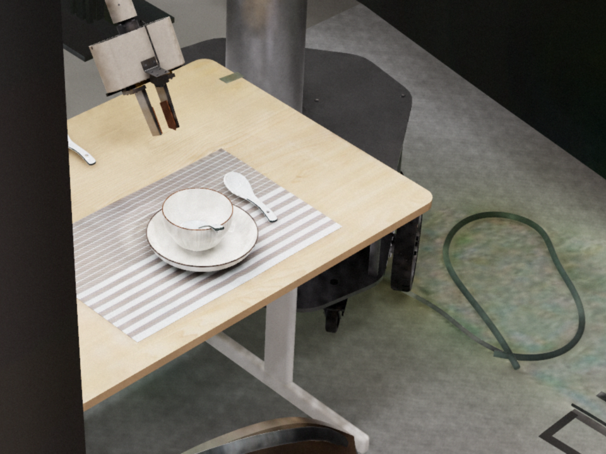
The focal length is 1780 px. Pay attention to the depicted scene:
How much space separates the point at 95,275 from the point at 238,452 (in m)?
0.607

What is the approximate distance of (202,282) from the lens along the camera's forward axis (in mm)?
2832

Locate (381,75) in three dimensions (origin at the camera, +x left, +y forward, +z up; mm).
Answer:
(-168, 3791, 324)

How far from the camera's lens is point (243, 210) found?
9.623 feet

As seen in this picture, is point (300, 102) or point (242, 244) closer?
point (242, 244)

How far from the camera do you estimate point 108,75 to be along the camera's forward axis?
2927mm

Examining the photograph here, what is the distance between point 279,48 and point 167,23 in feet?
1.605

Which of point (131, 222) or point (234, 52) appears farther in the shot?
point (234, 52)

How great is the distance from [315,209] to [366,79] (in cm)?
83.1

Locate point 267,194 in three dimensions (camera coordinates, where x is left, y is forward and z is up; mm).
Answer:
(60, 3028, 55)

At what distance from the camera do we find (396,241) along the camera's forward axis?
3.652 metres

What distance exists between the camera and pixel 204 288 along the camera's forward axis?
9.256 ft

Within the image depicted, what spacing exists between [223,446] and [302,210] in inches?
29.65

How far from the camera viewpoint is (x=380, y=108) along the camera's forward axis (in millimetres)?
3690

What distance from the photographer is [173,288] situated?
281.8 centimetres

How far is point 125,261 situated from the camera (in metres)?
2.867

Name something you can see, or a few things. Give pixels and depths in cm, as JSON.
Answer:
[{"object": "white bowl", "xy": [197, 207], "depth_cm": 292.1}, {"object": "white soup spoon", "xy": [238, 181], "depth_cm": 303.9}]

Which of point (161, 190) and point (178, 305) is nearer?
point (178, 305)
